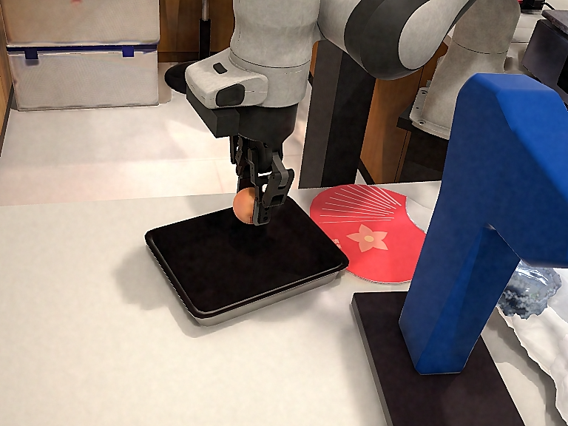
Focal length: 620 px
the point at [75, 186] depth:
2289 mm
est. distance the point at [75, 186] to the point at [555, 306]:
1906 mm
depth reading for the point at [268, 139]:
692 mm
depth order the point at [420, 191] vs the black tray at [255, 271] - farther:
The point at [420, 191]
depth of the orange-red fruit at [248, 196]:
773 mm
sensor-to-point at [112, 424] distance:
659 mm
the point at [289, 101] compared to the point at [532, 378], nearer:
The point at [289, 101]
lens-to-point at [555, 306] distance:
743 mm
